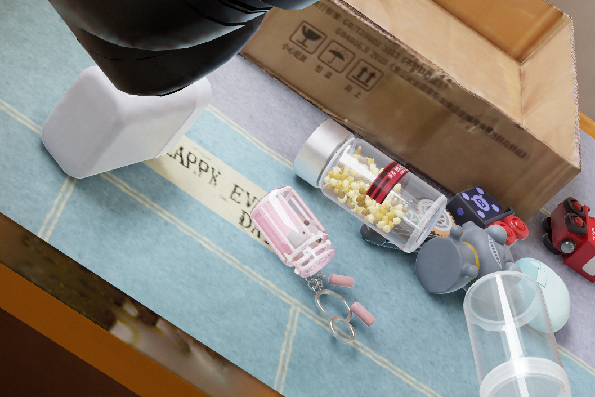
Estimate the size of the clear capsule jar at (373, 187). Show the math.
Actual size ≈ 8.0 cm
Edge pixels: (332, 158), (432, 229)
Size in the image = sqrt((432 - 332)^2 + (229 - 158)^2) = 123 px
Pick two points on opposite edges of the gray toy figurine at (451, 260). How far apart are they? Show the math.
Actual size ≈ 6.4 cm
Edge pixels: (416, 273), (505, 242)
Size in the image = sqrt((505 - 416)^2 + (273 - 242)^2) = 94 px
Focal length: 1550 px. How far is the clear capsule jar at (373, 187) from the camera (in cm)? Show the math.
Distance = focal length * actual size / size in the image = 1550 * 8.0 / 123 = 100.8 cm
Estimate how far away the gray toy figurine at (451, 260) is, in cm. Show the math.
Distance = focal length * actual size / size in the image = 1550 * 6.4 / 94 = 105.5 cm
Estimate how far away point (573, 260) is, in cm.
112.2
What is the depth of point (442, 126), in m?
1.064
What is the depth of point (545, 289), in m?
1.033
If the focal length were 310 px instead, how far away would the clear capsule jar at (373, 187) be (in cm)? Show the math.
Distance = focal length * actual size / size in the image = 310 * 8.0 / 123 = 20.2 cm
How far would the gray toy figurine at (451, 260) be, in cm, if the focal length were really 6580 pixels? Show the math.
Distance = focal length * actual size / size in the image = 6580 * 6.4 / 94 = 448.0 cm
